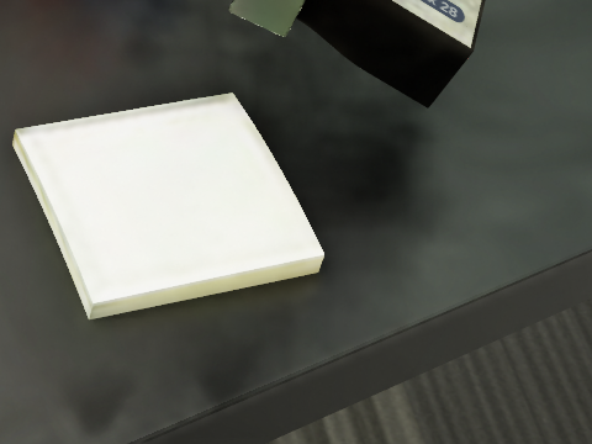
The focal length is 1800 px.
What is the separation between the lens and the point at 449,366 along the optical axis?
1.664m

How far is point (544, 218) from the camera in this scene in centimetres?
61.5

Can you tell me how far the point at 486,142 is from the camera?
25.11 inches

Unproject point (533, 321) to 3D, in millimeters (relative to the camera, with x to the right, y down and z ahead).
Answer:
(82, 34, 622)

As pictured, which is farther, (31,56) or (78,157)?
(31,56)

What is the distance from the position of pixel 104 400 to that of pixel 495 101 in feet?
0.667

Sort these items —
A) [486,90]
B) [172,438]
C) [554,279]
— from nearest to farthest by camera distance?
[172,438] → [554,279] → [486,90]

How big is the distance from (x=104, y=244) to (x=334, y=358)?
8.0 centimetres

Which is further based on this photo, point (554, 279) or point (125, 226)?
point (554, 279)

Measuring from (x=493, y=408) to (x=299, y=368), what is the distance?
1.108 metres

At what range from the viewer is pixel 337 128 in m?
0.629

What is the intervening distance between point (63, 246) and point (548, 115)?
0.636ft

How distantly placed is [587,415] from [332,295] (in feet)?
3.658

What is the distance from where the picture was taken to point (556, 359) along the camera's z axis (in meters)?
1.691

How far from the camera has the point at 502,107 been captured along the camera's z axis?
2.140 ft

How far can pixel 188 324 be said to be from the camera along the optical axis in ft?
1.820

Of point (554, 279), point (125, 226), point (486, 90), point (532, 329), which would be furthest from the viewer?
point (532, 329)

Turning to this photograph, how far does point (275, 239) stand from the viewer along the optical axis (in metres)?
0.573

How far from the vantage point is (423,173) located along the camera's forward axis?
621mm

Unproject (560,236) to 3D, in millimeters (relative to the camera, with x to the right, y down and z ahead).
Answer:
(90, 5, 611)

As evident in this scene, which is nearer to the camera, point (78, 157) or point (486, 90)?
point (78, 157)

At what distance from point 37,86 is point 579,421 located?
43.49 inches

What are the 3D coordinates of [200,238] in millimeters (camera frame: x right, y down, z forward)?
(-30, 5, 568)
